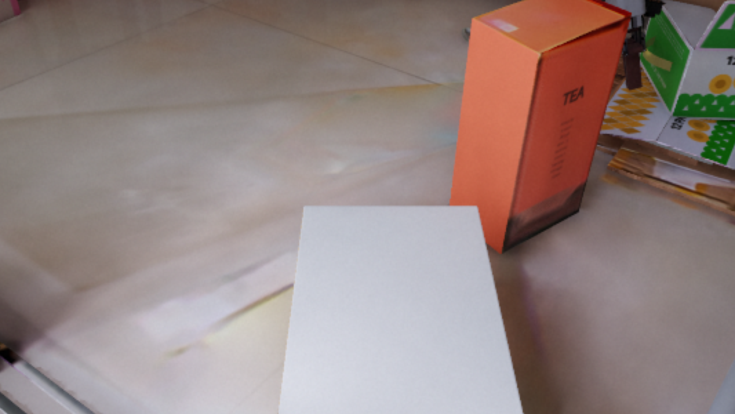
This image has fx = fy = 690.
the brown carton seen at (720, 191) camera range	101.7 centimeters
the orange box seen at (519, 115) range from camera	79.7 centimeters
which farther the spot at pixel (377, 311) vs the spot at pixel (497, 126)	the spot at pixel (497, 126)
